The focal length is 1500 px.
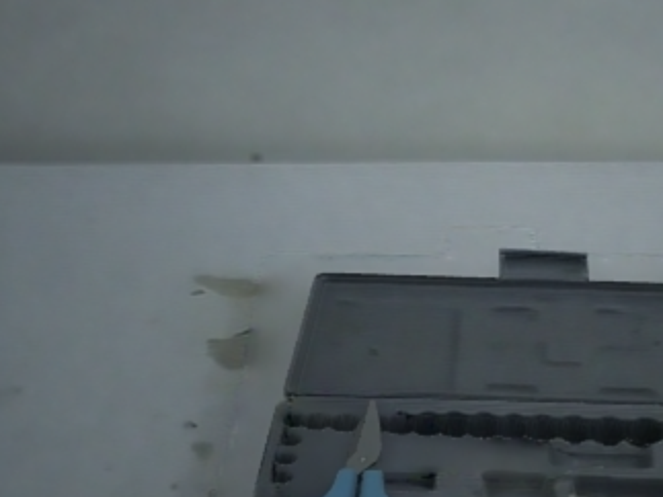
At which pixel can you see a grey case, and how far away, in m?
(522, 401), 0.701 m

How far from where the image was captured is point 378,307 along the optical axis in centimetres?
80.7

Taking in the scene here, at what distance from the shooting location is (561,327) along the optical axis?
2.562ft

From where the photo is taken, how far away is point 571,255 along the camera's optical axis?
0.834 metres

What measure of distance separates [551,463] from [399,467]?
0.218 ft

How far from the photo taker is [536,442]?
0.666m

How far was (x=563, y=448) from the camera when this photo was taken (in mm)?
667

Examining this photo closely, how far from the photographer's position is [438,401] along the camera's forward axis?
0.695 meters

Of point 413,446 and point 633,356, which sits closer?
point 413,446

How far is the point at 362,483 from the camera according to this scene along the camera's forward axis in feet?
2.072

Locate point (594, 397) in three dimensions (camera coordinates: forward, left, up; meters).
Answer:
(0.712, -0.125, -0.072)

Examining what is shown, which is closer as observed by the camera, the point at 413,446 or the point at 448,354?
the point at 413,446

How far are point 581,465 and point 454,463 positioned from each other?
0.186ft

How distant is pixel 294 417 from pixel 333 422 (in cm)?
1.8

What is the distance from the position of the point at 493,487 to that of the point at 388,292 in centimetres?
19.5

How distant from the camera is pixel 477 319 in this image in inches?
31.16

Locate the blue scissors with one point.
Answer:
[372,485]

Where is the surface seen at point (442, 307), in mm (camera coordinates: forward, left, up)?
(806, -59, -32)

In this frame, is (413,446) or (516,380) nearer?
(413,446)
